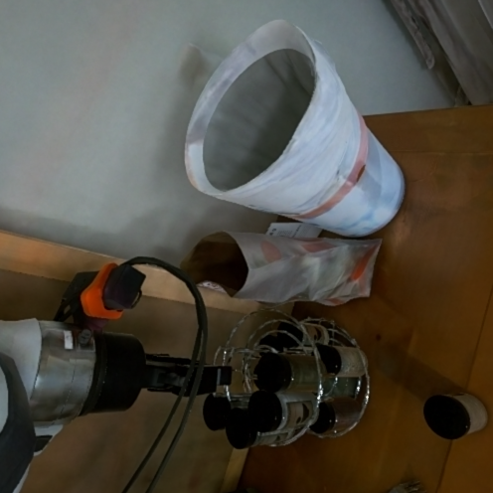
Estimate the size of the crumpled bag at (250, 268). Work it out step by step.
Actual size ≈ 32.3 cm
Opposite edges: (180, 265), (372, 275)
Size in the image = √((372 - 180)² + (275 - 265)²) = 192 px
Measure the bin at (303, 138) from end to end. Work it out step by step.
Actual size ≈ 29.4 cm
Opposite edges: (200, 94), (384, 148)
Size in the image = √((384 - 200)² + (148 - 94)²) = 192 px
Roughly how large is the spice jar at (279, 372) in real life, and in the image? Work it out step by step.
Actual size ≈ 7.9 cm
Opposite edges: (256, 372), (317, 372)
Size in the image = 317 - 256 = 61 px
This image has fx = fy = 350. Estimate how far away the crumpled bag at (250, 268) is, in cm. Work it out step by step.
Distance from the camera = focal length × actual size / size in the image = 350 × 32.3 / 192 = 58.9 cm
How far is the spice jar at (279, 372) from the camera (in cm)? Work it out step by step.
Distance from the camera = focal length × actual size / size in the image = 350 × 7.9 / 61 = 45.3 cm
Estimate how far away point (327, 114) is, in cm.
37.2
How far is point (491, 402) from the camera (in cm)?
44.1
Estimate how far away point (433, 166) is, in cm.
57.4
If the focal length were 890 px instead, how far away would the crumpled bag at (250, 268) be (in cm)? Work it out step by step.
Distance from the camera = focal length × actual size / size in the image = 890 × 32.3 / 192 = 149.7 cm
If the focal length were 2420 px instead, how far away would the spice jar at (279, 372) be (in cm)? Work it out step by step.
Distance from the camera = focal length × actual size / size in the image = 2420 × 7.9 / 61 = 313.4 cm
